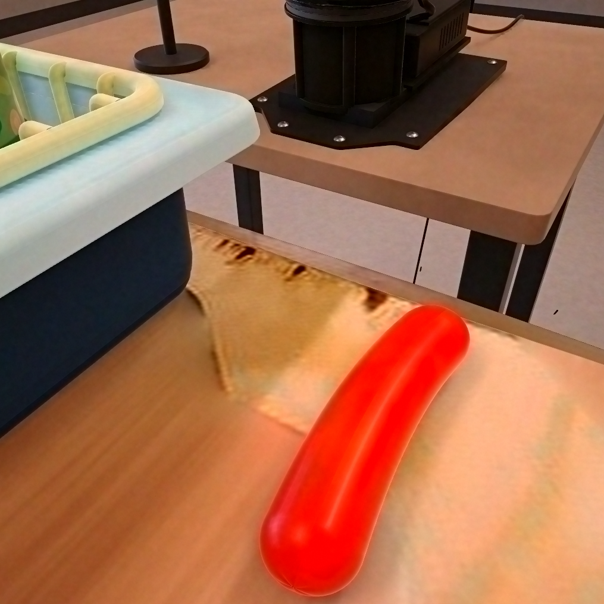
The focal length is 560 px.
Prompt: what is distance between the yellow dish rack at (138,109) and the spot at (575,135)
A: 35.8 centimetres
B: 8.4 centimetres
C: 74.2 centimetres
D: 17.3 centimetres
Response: A

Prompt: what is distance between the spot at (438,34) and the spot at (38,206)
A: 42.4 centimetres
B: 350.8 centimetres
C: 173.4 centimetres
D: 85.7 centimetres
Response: A

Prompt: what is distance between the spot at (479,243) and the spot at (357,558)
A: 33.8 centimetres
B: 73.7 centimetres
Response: A

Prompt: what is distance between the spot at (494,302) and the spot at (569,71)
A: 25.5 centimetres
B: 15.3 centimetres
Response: A

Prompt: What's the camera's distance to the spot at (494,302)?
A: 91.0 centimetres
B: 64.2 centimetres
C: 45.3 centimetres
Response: C

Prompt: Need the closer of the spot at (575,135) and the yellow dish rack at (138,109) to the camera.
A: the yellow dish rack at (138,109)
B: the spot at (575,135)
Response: A

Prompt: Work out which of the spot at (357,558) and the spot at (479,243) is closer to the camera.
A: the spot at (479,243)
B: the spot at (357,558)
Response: B

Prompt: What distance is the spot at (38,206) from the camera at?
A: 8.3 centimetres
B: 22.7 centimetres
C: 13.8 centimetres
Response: C

